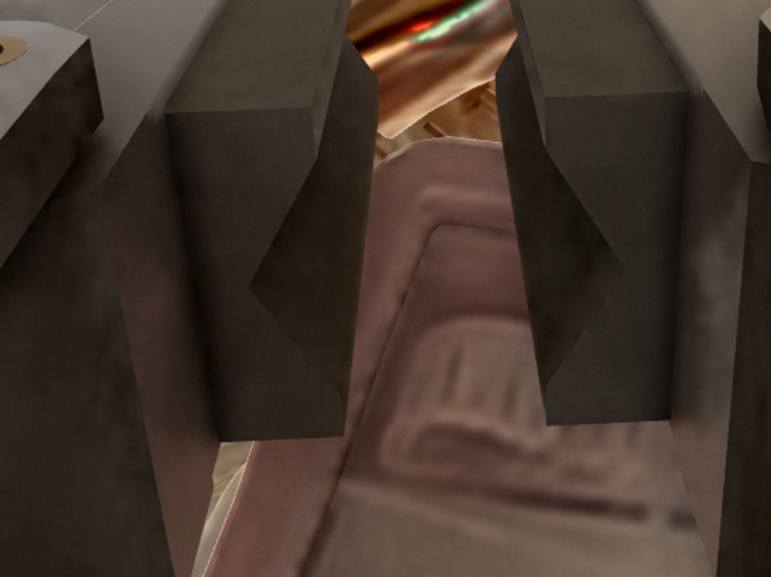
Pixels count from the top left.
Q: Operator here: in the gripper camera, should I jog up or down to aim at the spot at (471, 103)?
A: Go down to aim at the spot at (471, 103).
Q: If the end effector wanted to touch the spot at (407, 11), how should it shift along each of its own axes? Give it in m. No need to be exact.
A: It needs 0.00 meters left, 0.01 meters down and 0.04 meters forward.
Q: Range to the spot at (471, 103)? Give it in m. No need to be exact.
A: 0.21 meters from the camera.
